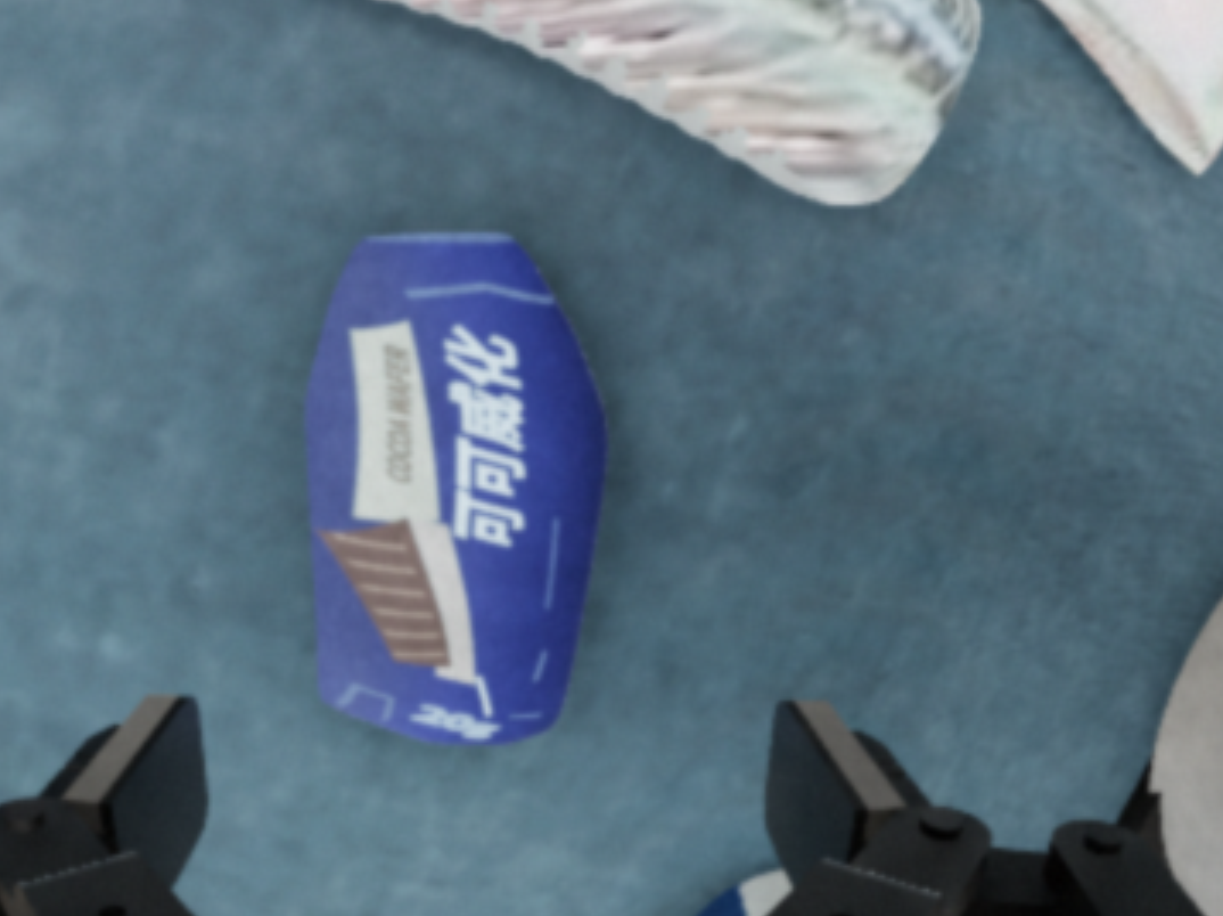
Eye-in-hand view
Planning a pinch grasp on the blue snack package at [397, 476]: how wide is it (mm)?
69 millimeters.
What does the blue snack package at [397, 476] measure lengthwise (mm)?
121 millimeters.
